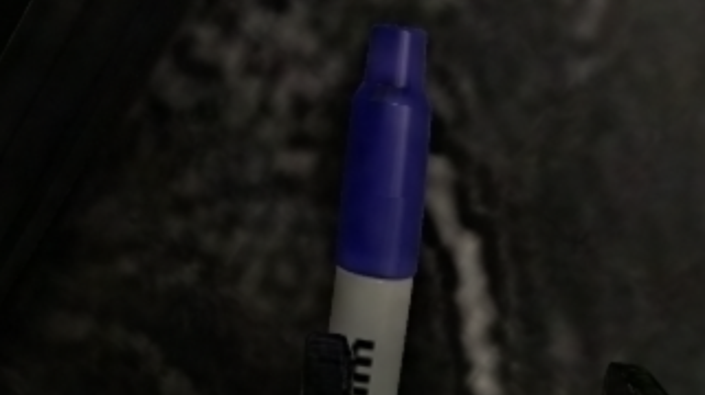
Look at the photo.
The spot at x=113, y=358 and the marker seen at x=396, y=183: which of them is farther from the lens?
Options: the marker seen at x=396, y=183 | the spot at x=113, y=358

the spot at x=113, y=358

How far does the spot at x=526, y=84 lie from the point of view of this shot?
Options: 22.8 cm | 45.9 cm | 11.3 cm

22.8 cm

I'm checking: the spot at x=367, y=141 further than 9 cm from the camera?
Options: No | Yes

Yes

What's the spatial distance between the marker seen at x=396, y=183 and the spot at x=297, y=209?
Options: 14.9 cm | 7.3 cm | 3.6 cm

3.6 cm

Would you say the spot at x=297, y=209 sits under 60 cm away from the camera?
Options: Yes | No

Yes

Give the depth of the spot at x=510, y=18 relative to the camera.
Options: 49.6 cm | 22.7 cm

22.7 cm

